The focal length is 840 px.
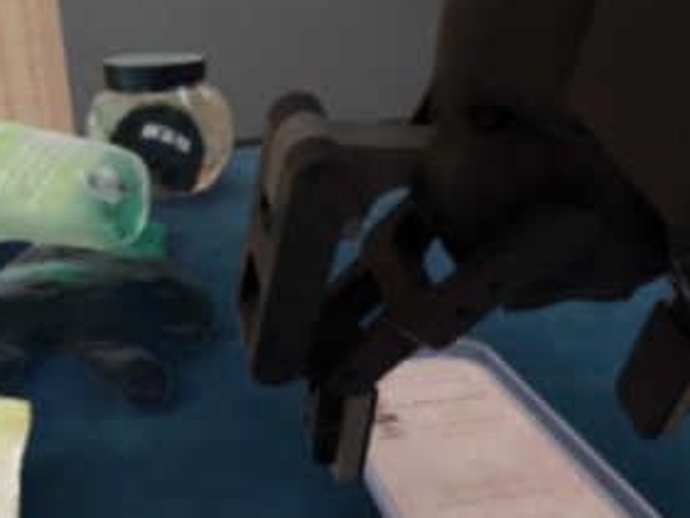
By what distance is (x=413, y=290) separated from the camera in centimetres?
18.2

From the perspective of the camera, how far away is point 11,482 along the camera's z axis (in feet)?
0.678

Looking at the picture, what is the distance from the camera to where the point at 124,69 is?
0.529 metres

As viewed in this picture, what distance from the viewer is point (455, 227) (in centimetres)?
17.1

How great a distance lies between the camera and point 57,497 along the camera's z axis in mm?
240

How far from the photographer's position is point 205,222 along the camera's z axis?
0.505 meters

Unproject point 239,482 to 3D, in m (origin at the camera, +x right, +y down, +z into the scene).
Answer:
(-0.033, 0.069, 0.250)

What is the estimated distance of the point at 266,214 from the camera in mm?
174

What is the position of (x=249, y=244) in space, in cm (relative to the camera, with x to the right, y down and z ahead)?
(-2.1, -0.3, 18.4)

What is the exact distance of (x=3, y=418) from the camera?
23.7 centimetres

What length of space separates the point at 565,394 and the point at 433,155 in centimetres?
17.2
